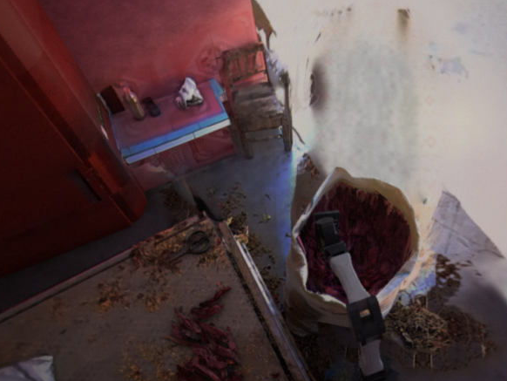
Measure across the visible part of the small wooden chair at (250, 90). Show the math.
Actual size ≈ 55.9 cm
Opposite edges: (238, 51), (266, 141)
Apparent size = √((266 - 238)² + (141 - 51)²) = 94 px
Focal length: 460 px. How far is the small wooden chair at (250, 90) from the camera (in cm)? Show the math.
Distance = focal length · actual size / apparent size = 460 · 55.9 / 94 = 273.6 cm
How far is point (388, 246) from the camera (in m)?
1.880
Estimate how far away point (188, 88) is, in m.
2.708
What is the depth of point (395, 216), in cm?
194.3
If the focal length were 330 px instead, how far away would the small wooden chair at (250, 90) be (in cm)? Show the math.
Distance = focal length · actual size / apparent size = 330 · 55.9 / 94 = 196.2 cm
